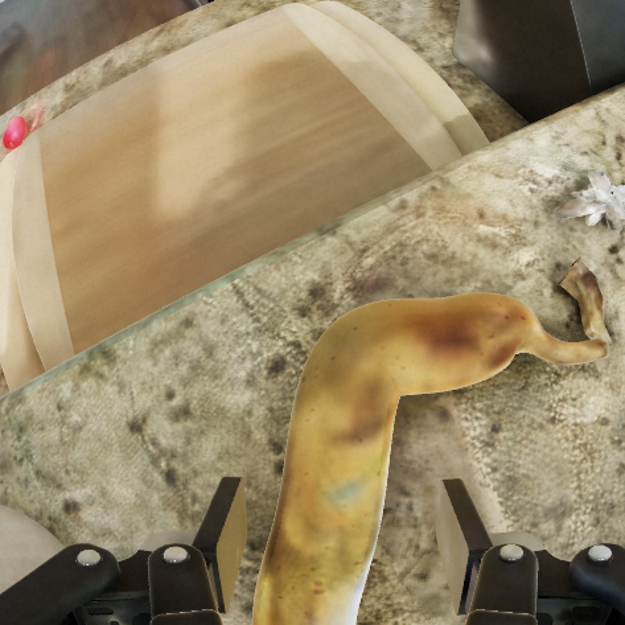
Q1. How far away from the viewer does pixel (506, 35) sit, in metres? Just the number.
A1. 0.315

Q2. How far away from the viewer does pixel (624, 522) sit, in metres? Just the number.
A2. 0.145

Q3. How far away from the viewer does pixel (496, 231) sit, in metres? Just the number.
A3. 0.202

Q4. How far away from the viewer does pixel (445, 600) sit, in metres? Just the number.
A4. 0.149

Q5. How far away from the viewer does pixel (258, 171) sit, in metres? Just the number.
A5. 0.339

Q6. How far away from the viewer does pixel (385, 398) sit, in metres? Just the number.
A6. 0.153

